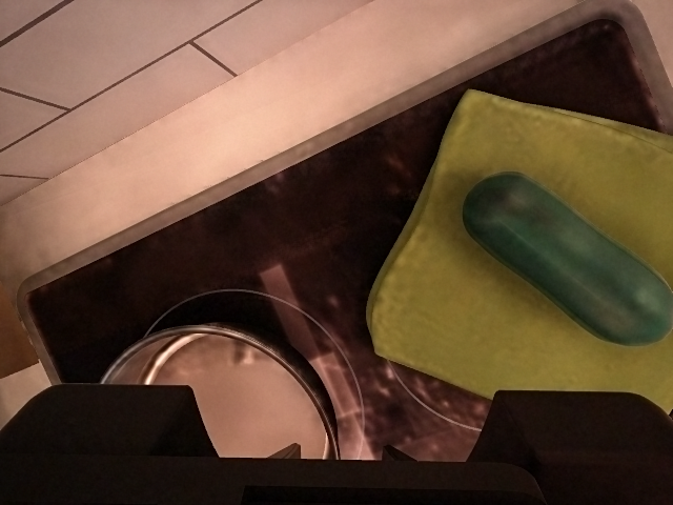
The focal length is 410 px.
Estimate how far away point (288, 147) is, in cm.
16.4
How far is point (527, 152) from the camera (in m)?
0.140
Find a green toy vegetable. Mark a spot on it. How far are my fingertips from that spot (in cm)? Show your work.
Where the fingertips would meet: at (341, 453), depth ≈ 15.2 cm
Green toy vegetable: at (569, 256), depth ≈ 11.7 cm
Ahead = object depth − fingertip depth = 11.7 − 15.2 = -3.5 cm
Right of the fingertips ≈ 6.5 cm
Down from the fingertips ≈ -7.4 cm
Total distance = √(ahead² + right² + down²) = √((-3.5)² + 6.5² + (-7.4)²) = 10.5 cm
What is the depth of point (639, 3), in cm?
14.0
